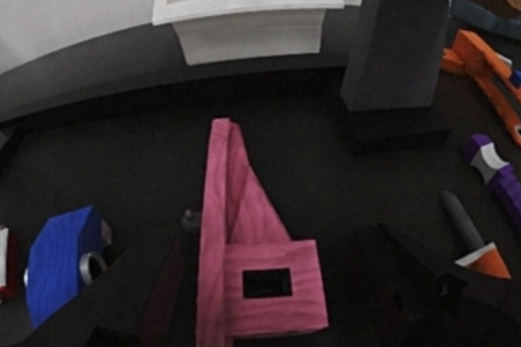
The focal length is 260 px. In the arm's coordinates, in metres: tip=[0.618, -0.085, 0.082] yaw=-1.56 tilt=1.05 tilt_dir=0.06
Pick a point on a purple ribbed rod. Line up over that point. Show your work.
Purple ribbed rod: at (490, 167)
Going straight down, the gripper lands at: (267, 267)
Gap right in the image ≈ 0.136 m
Gap up in the image ≈ 0.030 m
Image right, in the arm's axes = (cos(yaw), sin(yaw)) = (cos(-1.56), sin(-1.56)) = (0.011, -1.000)
Image up, in the arm's axes = (-sin(yaw), cos(yaw)) = (1.000, 0.011)
Move = gap right × image right + gap up × image up = 0.136 × (0.011, -1.000) + 0.030 × (1.000, 0.011) = (0.031, -0.136) m
Target = tip + move = (0.618, -0.085) + (0.031, -0.136) = (0.649, -0.221) m
Length of the move = √(0.031² + (-0.136)²) = 0.139 m
Lined up before moving (within 0.02 m)? 0.139 ≥ 0.02, so no
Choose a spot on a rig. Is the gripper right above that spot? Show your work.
Rig: at (377, 91)
Going straight down, the gripper lands at: (267, 267)
Gap right in the image ≈ 0.070 m
Gap up in the image ≈ 0.083 m
Image right, in the arm's axes = (cos(yaw), sin(yaw)) = (cos(-1.56), sin(-1.56)) = (0.011, -1.000)
Image up, in the arm's axes = (-sin(yaw), cos(yaw)) = (1.000, 0.011)
Move = gap right × image right + gap up × image up = 0.070 × (0.011, -1.000) + 0.083 × (1.000, 0.011) = (0.084, -0.069) m
Target = tip + move = (0.618, -0.085) + (0.084, -0.069) = (0.702, -0.154) m
Length of the move = √(0.084² + (-0.069)²) = 0.109 m
Lined up (within 0.02 m)? 0.109 ≥ 0.02, so no
